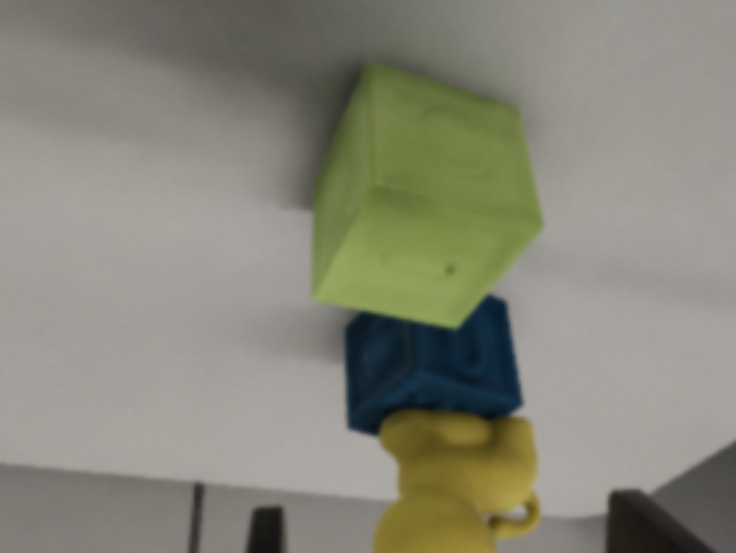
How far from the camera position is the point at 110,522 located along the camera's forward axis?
0.45 metres

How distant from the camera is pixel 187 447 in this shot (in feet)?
1.43

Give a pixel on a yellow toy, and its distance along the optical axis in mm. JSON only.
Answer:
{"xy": [466, 450], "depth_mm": 285}

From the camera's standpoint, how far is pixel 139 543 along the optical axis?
443 millimetres

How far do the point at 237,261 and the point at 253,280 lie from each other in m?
0.01

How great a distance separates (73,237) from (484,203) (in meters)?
0.17

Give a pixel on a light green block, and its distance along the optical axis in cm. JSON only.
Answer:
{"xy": [421, 253], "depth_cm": 22.2}

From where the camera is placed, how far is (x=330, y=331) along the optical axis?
34.5 cm

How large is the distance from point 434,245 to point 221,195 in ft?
0.31

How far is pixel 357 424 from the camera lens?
305 millimetres

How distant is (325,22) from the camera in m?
0.22

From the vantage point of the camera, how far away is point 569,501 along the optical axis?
524mm

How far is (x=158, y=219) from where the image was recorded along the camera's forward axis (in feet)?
0.93

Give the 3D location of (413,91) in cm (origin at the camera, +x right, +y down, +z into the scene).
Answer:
(1.3, -5.5, 23.3)

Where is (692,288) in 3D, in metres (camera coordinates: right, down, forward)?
(0.142, 0.008, 0.331)
